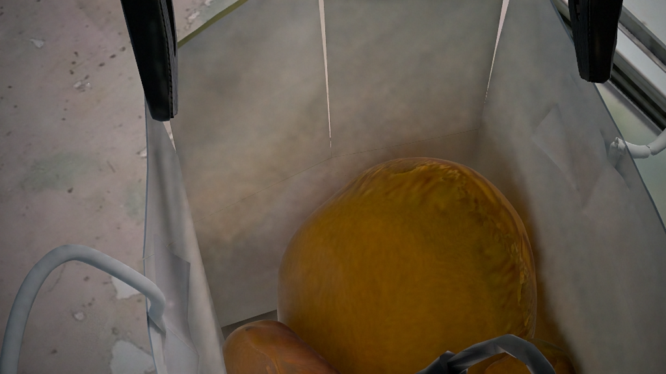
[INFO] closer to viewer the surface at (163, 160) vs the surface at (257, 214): the surface at (163, 160)
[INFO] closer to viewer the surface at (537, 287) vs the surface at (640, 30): the surface at (537, 287)
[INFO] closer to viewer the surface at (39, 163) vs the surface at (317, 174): the surface at (317, 174)
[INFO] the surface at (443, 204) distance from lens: 48.4 centimetres
